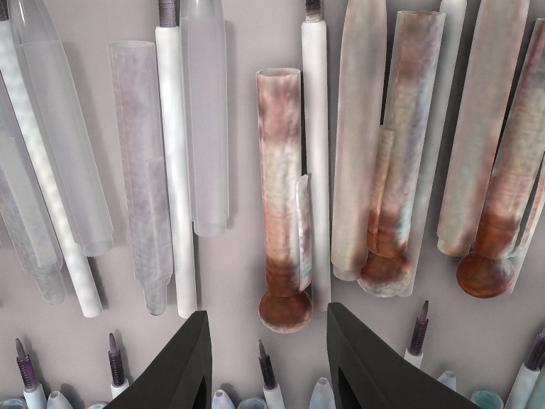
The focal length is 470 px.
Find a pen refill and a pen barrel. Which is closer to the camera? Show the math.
Pen refill: pixel (320, 263), depth ≈ 14.2 cm
Pen barrel: pixel (50, 87), depth ≈ 10.9 cm
Depths: 10.9 < 14.2
Answer: pen barrel
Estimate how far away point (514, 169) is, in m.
0.13
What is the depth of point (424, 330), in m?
0.16
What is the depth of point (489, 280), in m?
0.14
